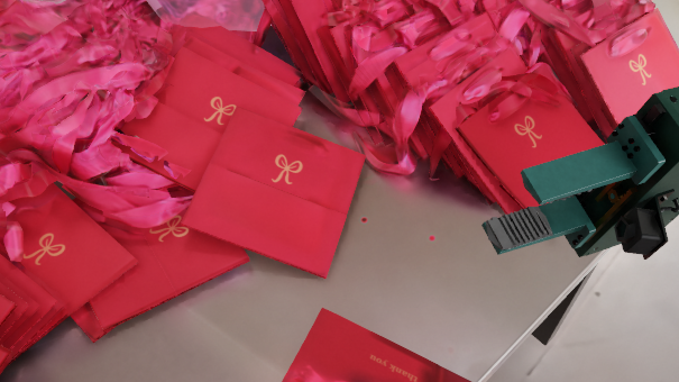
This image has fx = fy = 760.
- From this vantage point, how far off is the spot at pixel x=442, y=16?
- The spot at pixel x=442, y=16 sits about 830 mm away.
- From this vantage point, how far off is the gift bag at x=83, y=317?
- The gift bag at x=83, y=317 sits about 666 mm away.
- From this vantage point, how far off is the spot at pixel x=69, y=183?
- The spot at pixel x=69, y=183 sits about 712 mm away.
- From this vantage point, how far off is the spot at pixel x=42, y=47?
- The spot at pixel x=42, y=47 sits about 757 mm away.
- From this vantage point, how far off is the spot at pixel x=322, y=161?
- The spot at pixel x=322, y=161 sits about 767 mm away.
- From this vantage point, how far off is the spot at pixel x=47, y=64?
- The spot at pixel x=47, y=64 sits about 755 mm away.
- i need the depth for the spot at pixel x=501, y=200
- It's roughly 765 mm from the lens.
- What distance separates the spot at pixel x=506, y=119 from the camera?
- About 784 mm.
